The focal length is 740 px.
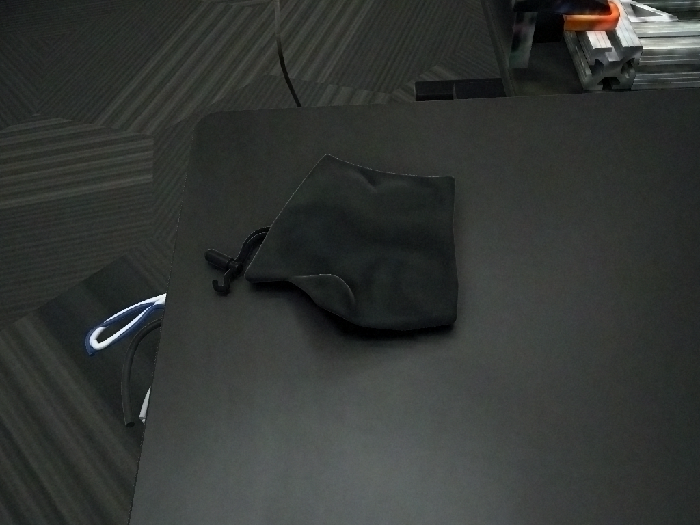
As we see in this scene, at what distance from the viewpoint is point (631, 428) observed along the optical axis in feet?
1.145

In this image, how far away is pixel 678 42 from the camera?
0.560 m

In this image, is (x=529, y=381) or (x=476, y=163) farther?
(x=476, y=163)

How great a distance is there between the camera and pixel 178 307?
0.406 meters

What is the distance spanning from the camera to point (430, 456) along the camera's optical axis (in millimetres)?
343

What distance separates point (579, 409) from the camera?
0.357 meters

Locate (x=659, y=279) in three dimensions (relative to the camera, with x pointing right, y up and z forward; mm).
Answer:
(171, -10, 408)

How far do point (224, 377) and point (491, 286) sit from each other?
6.02 inches

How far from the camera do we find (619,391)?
36.2 centimetres

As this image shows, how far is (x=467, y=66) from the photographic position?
204.2cm

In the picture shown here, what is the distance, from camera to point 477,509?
0.325 m

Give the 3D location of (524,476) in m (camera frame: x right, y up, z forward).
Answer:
(0.079, -0.097, 0.335)

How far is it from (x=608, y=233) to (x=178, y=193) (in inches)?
56.29

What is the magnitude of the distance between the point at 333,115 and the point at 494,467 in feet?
0.903

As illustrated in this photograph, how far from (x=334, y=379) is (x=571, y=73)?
36.5 centimetres

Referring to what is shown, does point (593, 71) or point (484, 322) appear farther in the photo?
point (593, 71)

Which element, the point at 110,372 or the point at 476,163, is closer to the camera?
the point at 476,163
